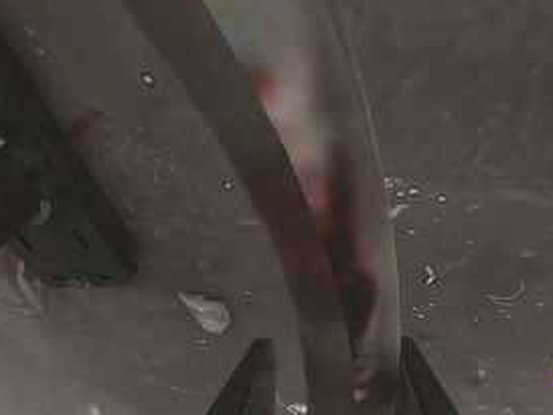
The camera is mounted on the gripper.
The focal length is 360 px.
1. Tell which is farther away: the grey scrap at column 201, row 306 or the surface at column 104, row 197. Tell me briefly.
The grey scrap at column 201, row 306, it's more distant.
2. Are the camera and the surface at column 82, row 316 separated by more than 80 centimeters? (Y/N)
N.
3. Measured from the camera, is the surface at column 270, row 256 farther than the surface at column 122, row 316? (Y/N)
N.
